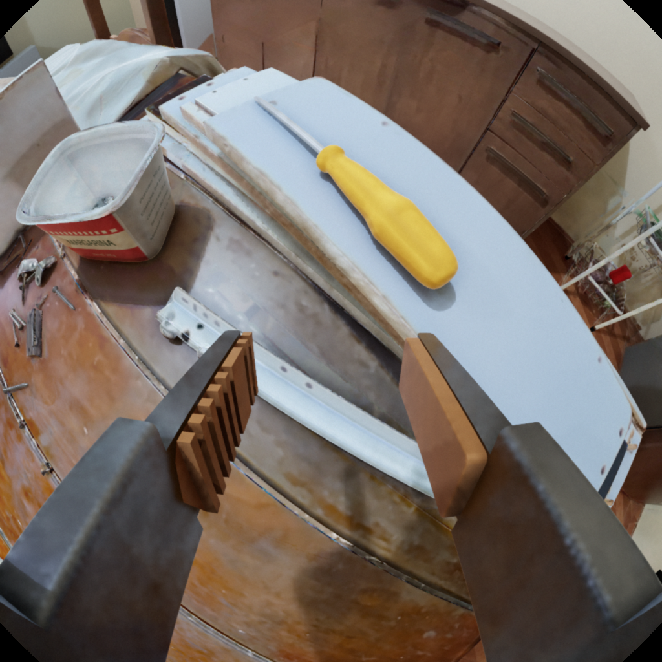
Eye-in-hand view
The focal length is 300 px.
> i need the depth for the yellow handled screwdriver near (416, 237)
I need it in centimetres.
approximately 11.8cm
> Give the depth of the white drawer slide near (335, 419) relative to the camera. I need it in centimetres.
approximately 19.0cm
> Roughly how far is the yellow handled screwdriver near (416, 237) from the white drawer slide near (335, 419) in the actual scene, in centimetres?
approximately 12.4cm
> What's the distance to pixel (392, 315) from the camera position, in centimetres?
approximately 13.9cm
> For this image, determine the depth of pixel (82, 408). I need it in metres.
approximately 0.173m
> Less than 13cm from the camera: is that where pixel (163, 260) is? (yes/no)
no
